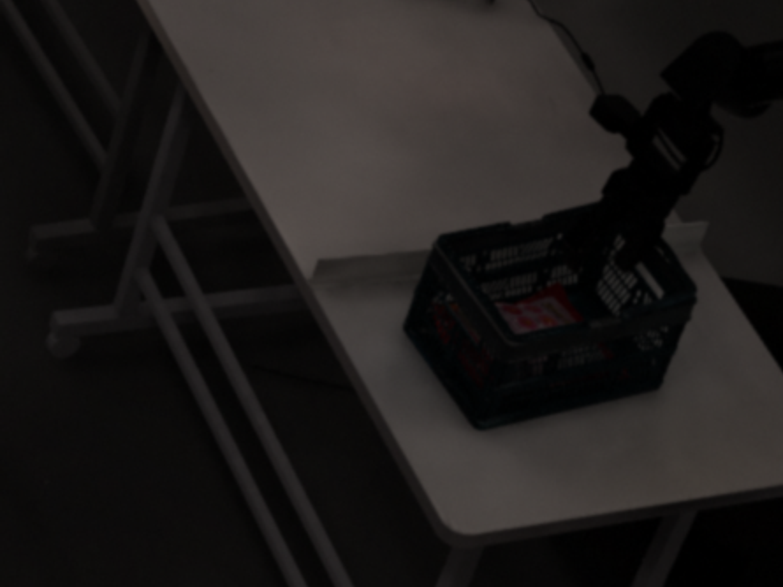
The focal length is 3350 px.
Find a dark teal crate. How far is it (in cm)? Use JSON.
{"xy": [680, 290], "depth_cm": 435.5}
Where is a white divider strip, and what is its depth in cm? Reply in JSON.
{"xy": [352, 266], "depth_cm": 438.3}
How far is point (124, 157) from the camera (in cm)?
525.2
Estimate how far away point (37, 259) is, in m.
5.317
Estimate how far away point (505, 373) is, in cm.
421.3
